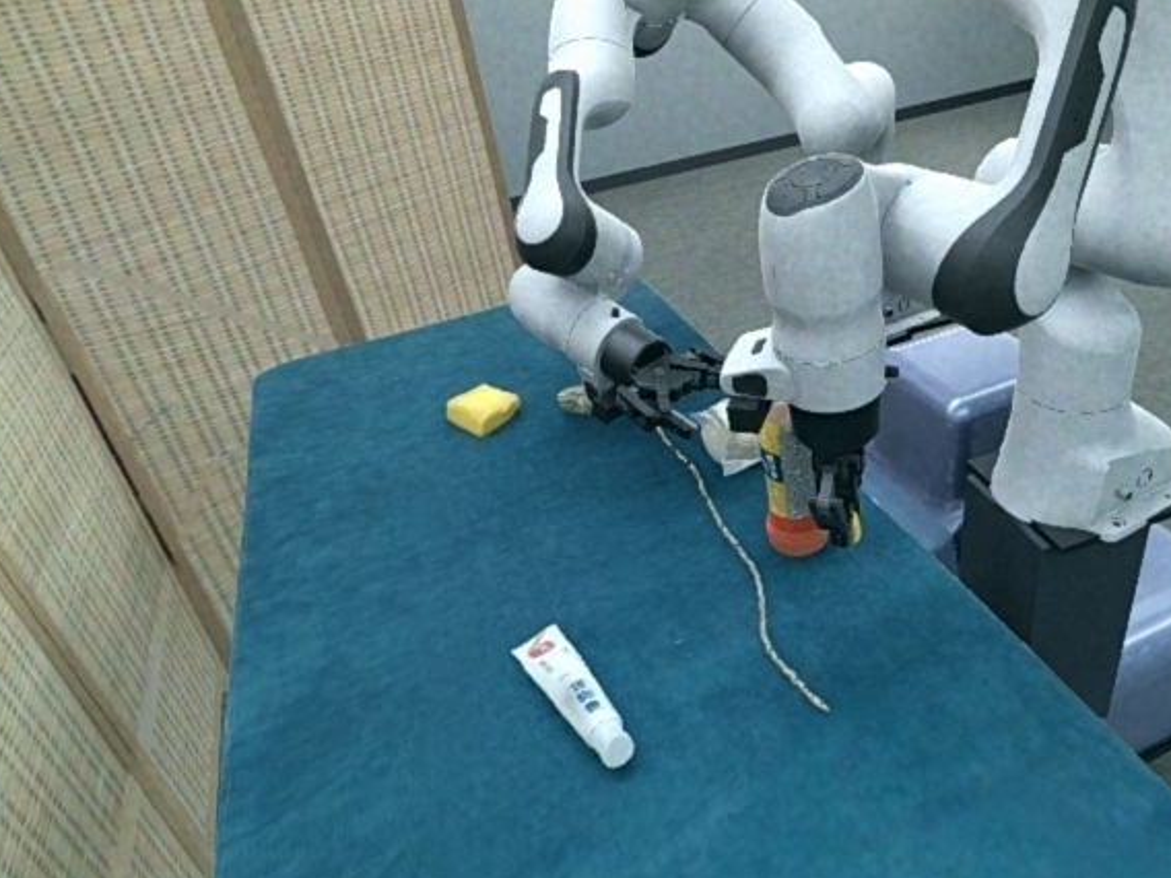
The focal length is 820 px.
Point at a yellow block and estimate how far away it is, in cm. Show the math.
Pixel: (487, 415)
Edges: (454, 424), (515, 394)
Size in pixels = sqrt((515 - 454)^2 + (424 - 394)^2) = 68 px
Actual size ≈ 9.9 cm
Depth = focal length * actual size / size in pixels = 820 * 9.9 / 68 = 119.4 cm
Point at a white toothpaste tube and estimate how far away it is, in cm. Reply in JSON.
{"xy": [588, 707], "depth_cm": 71.8}
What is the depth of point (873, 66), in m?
1.19
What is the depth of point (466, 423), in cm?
118.9
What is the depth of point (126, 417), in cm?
150.9
